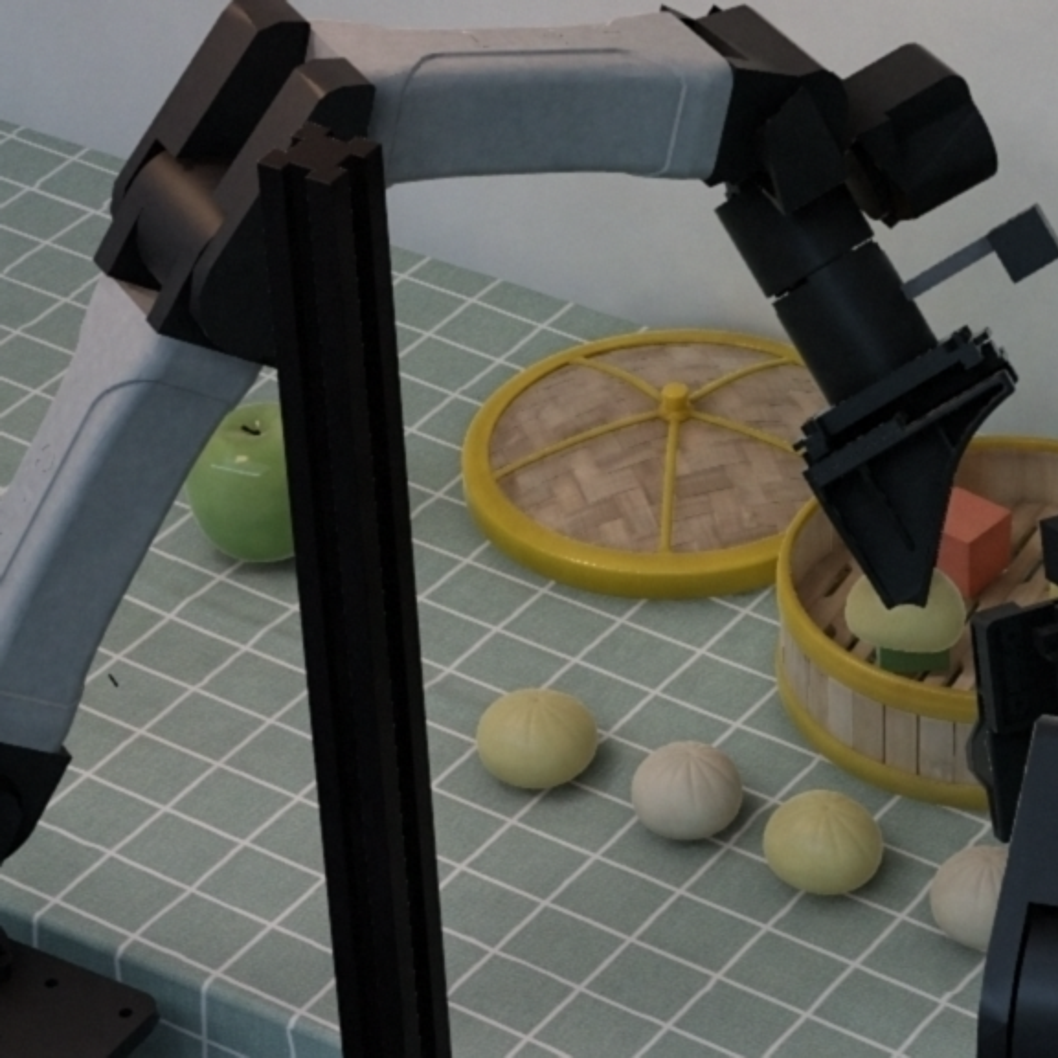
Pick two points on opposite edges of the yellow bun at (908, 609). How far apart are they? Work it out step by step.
Physical size ≈ 5.4 cm
Opposite edges: (844, 609), (965, 609)
Size in the image = 965 - 844 = 121 px
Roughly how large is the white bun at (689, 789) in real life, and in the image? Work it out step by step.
Physical size ≈ 5.1 cm
Opposite edges: (631, 789), (741, 789)
Size in the image = 741 - 631 = 110 px
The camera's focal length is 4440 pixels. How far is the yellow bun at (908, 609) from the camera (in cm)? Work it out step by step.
Depth = focal length × physical size / size in the image = 4440 × 5.4 / 121 = 198.1 cm
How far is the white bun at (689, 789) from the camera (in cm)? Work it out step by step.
Depth = focal length × physical size / size in the image = 4440 × 5.1 / 110 = 205.9 cm
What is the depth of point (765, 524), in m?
2.223
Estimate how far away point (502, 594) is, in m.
2.209
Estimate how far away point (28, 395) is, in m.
2.349
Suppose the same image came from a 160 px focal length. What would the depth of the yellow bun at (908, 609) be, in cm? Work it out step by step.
Depth = focal length × physical size / size in the image = 160 × 5.4 / 121 = 7.1 cm
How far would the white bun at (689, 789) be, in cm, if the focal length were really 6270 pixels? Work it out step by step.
Depth = focal length × physical size / size in the image = 6270 × 5.1 / 110 = 290.7 cm
